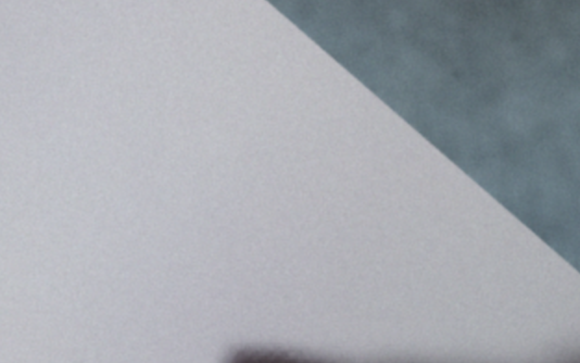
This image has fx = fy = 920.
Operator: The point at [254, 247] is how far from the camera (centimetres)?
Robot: 14.6 centimetres
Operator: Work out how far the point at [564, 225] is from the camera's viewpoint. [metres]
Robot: 0.947 metres
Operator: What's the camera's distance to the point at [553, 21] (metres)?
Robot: 0.950 metres
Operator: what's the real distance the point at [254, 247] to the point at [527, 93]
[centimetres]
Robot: 85.3 centimetres
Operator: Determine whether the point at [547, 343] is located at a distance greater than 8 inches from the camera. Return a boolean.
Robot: false
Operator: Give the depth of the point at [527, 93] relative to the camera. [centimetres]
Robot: 95.3 centimetres
